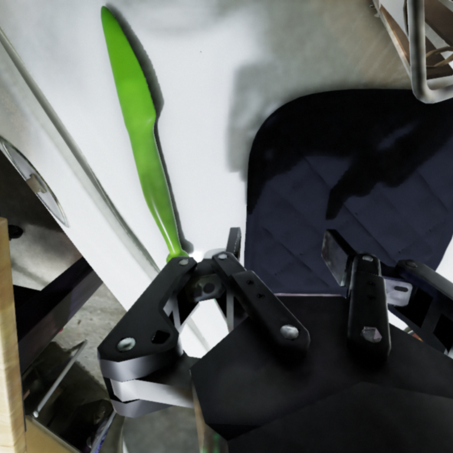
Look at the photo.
Q1. From the wrist camera view, how far is the green plastic utensil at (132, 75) from the fingertips? Roughly is fine.
A1. 0.14m.

Q2. gripper has to go right for the surface at (247, 109)? Write 1 for yes and 0 for no.
A2. 0

Q3. What distance lies between the surface at (213, 15) and the tips of the gripper? Roughly is fine.
A3. 0.15m.

Q4. How far does the surface at (172, 125) sit from the gripper fingertips? Roughly is fine.
A4. 0.11m.

Q5. What is the depth gap between the gripper fingertips and the surface at (247, 109), along the approach direction only? Roughly is fine.
A5. 0.03m.

